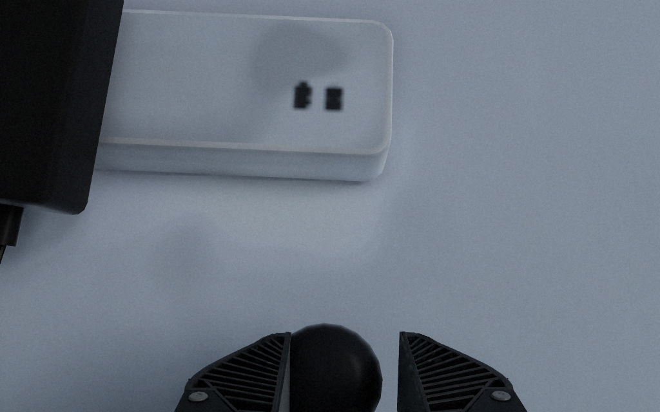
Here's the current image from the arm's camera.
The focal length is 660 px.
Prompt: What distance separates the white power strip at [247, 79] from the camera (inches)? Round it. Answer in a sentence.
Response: The white power strip at [247, 79] sits 10 inches from the camera.

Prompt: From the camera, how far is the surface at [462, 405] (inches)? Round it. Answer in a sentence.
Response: The surface at [462, 405] appears at a camera distance of 6 inches.

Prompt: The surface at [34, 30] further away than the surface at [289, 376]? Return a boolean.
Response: True

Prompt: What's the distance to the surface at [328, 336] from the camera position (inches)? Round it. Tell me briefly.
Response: The surface at [328, 336] sits 8 inches from the camera.

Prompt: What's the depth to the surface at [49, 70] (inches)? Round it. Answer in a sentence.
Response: As far as I can tell, the surface at [49, 70] is 9 inches from the camera.

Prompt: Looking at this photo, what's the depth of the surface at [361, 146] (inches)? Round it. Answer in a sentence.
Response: In camera coordinates, the surface at [361, 146] has a depth of 10 inches.

